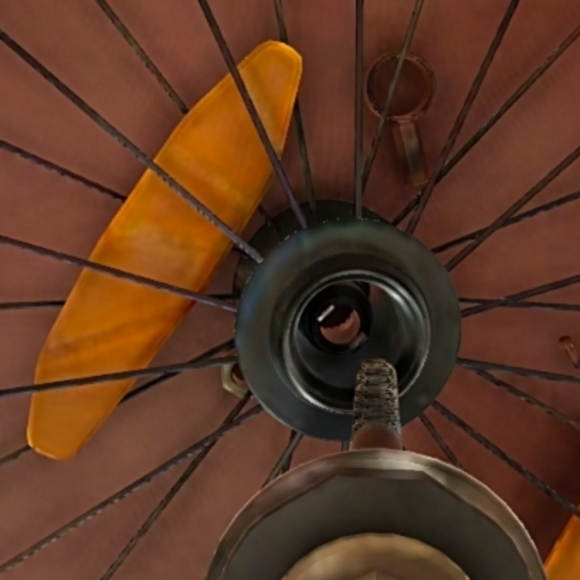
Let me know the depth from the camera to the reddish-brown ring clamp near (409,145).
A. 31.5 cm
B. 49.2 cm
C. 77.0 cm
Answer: A
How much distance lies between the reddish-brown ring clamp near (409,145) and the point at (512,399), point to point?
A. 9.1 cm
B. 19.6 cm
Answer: A
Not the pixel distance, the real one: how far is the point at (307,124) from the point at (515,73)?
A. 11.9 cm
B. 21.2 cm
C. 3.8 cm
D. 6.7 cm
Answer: D
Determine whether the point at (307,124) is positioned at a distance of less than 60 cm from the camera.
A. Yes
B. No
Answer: A
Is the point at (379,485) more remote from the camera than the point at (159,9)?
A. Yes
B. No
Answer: B
